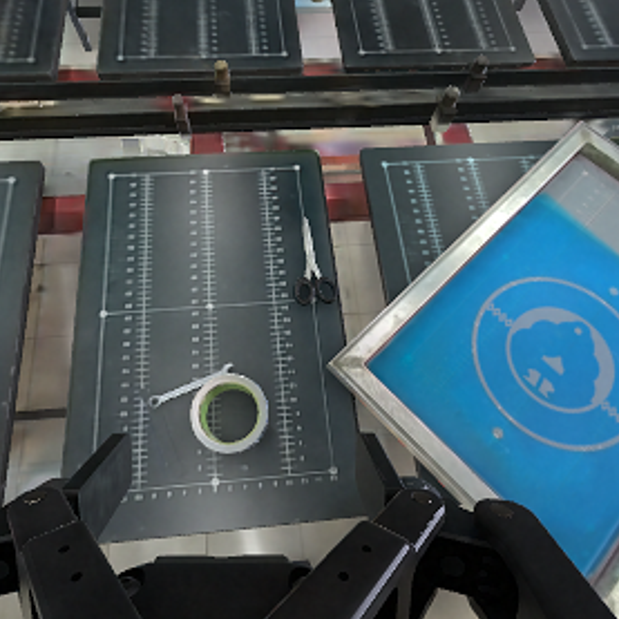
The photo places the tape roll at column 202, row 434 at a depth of 480mm.
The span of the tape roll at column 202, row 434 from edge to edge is 97mm.
